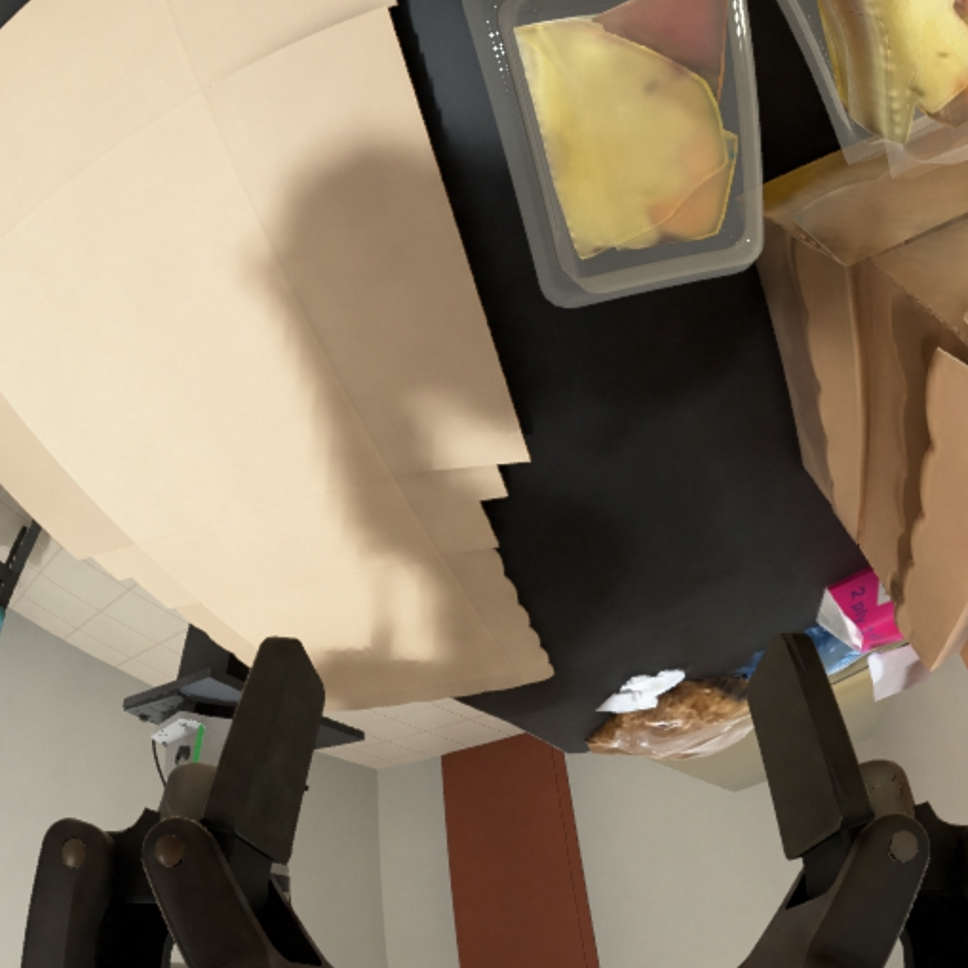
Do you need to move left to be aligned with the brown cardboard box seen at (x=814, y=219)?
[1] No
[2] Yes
[1] No
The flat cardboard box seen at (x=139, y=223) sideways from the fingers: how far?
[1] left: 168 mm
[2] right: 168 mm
[1] left: 168 mm
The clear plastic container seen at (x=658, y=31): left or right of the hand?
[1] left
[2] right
[2] right
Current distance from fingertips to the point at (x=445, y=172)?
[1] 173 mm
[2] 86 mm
[1] 173 mm
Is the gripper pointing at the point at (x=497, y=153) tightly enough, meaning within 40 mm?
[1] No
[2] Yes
[1] No
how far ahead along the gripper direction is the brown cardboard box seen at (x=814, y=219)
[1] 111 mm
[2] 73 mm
[1] 111 mm
